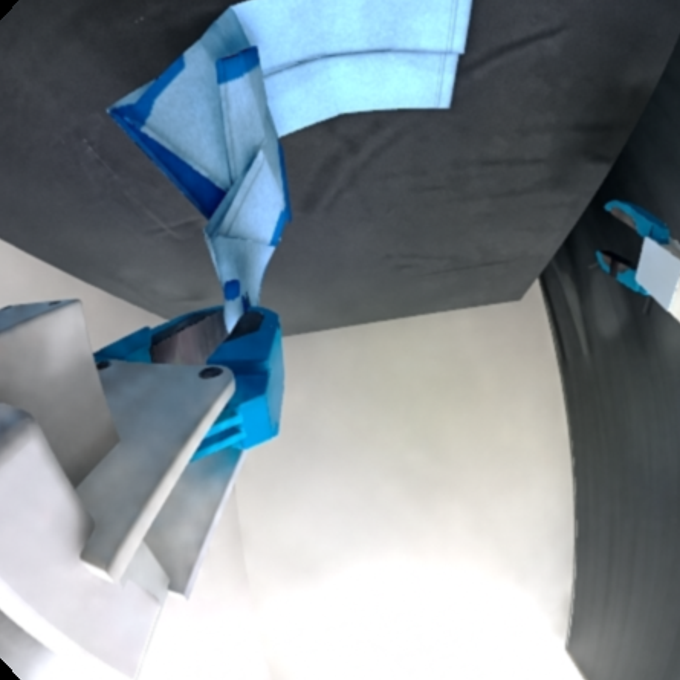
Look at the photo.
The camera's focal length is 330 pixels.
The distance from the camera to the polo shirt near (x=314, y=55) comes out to 0.232 m.
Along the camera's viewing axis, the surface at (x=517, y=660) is 0.644 m out.
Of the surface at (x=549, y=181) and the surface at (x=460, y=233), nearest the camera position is the surface at (x=549, y=181).
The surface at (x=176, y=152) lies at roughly 0.125 m from the camera.
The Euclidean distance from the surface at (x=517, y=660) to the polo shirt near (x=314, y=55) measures 1.607 m.
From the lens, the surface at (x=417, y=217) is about 0.537 m away.
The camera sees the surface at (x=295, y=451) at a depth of 1.062 m.
